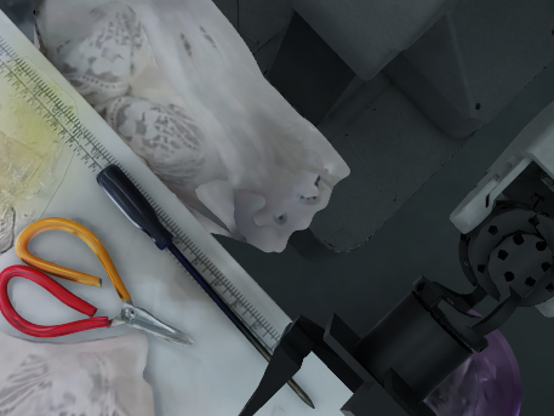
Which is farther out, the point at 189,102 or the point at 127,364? the point at 189,102
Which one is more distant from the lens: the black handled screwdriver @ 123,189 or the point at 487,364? the point at 487,364
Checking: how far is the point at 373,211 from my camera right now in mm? approx. 1267mm
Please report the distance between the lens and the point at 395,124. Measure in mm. approx. 1295mm
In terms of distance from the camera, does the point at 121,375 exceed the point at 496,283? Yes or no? yes
